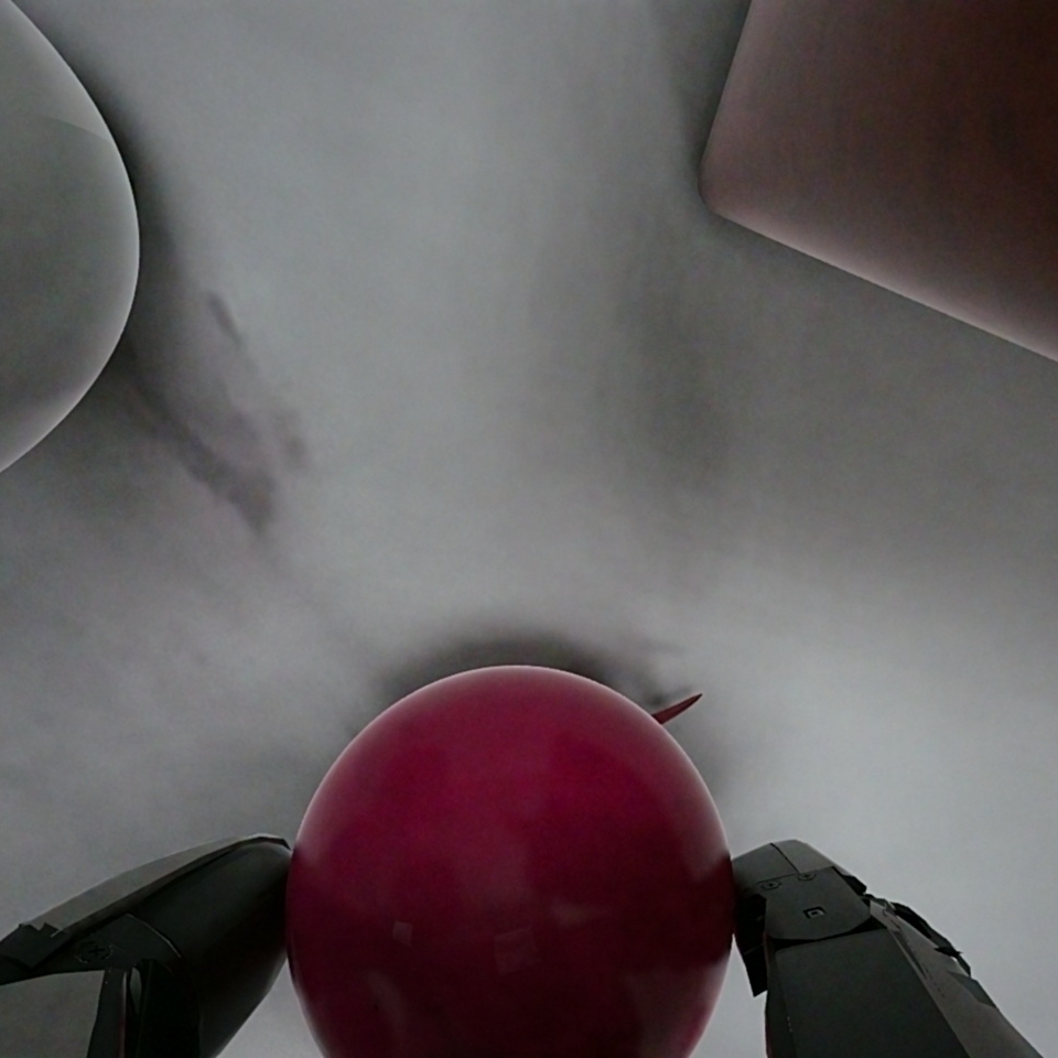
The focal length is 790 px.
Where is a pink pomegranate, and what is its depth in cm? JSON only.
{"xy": [487, 906], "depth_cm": 10.7}
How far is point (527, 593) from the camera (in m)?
0.180
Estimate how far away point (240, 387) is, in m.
0.164
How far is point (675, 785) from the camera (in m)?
0.128
